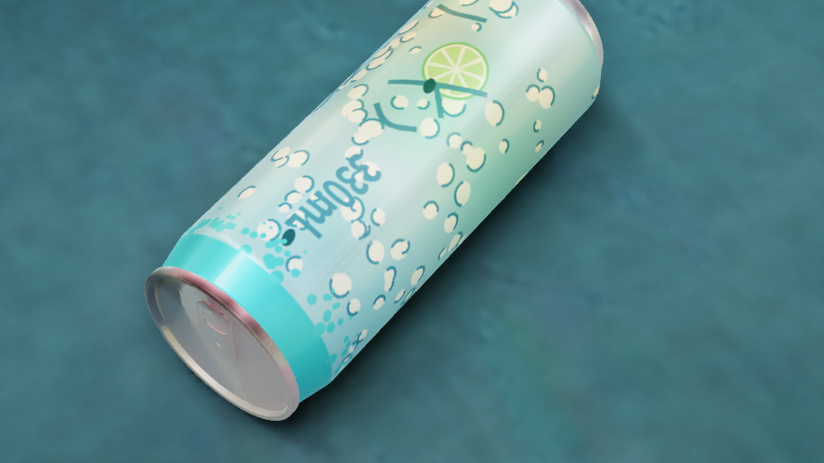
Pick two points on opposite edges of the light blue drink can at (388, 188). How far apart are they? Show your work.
Real size: about 5.6 cm
Edge pixels: (312, 112), (452, 252)
Size in the image = sqrt((452 - 312)^2 + (252 - 112)^2) = 198 px
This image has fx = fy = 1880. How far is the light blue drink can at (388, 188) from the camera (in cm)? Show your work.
Distance = focal length * real size / size in the image = 1880 * 5.6 / 198 = 53.2 cm
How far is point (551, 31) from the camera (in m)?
0.544
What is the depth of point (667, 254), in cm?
56.0
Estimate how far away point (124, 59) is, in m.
0.606
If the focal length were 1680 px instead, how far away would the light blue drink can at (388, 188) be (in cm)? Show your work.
Distance = focal length * real size / size in the image = 1680 * 5.6 / 198 = 47.5 cm
